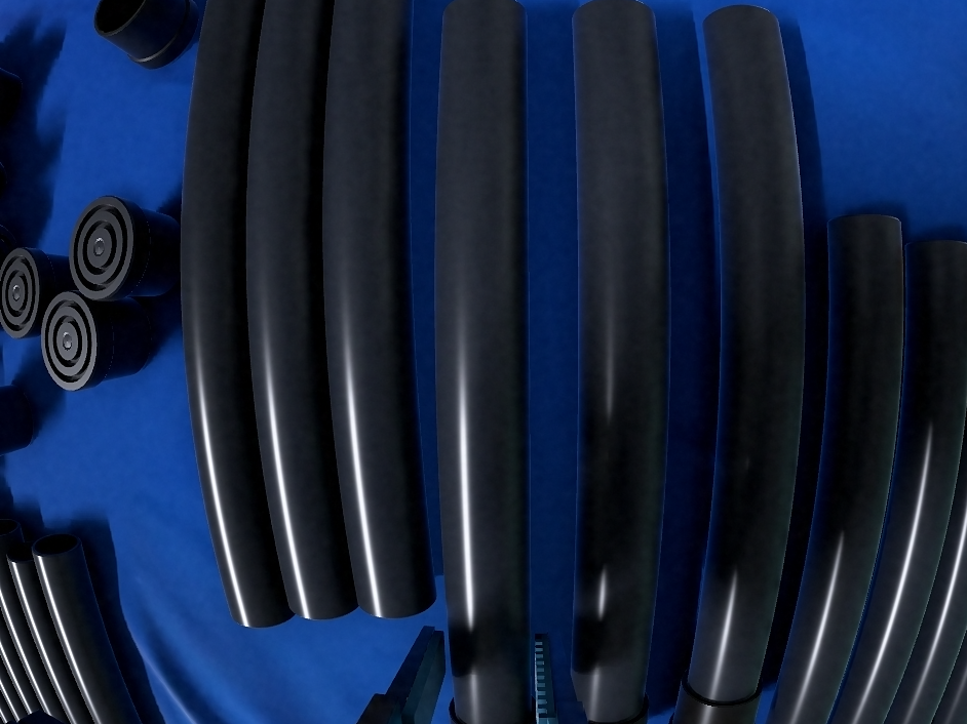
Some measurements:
Q: Which way is point 103,655 from the hand, and how far along each of the hand's axes? I need it in m. A rough figure will do. Use a full sentence.
A: To bring the fingertips to point 103,655, the gripper must move 0.18 metres to the left, 0.04 metres down and 0.01 metres forward.
